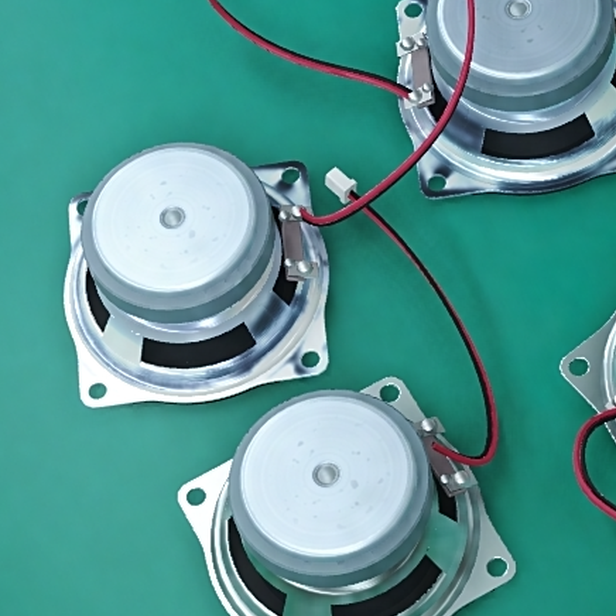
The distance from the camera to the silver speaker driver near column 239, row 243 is 68.7 centimetres.
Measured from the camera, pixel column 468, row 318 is 70.9 centimetres away.
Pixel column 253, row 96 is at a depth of 74.8 centimetres.
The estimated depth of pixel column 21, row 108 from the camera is 75.6 centimetres.
